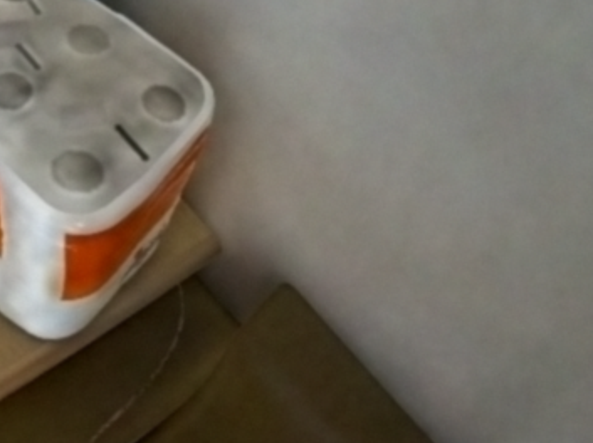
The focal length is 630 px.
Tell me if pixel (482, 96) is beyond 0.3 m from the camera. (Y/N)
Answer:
Y.
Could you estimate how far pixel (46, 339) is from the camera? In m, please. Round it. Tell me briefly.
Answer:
Roughly 0.69 m from the viewpoint.
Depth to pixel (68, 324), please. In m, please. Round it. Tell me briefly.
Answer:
Estimated at 0.66 m.
